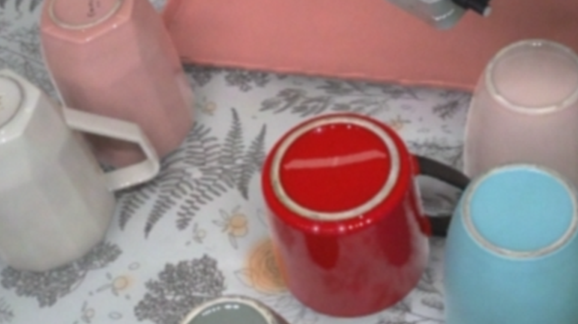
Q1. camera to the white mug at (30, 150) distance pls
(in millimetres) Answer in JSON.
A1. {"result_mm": 584}

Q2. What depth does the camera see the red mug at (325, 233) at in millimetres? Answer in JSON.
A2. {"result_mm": 537}

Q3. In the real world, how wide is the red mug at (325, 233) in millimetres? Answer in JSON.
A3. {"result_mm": 112}

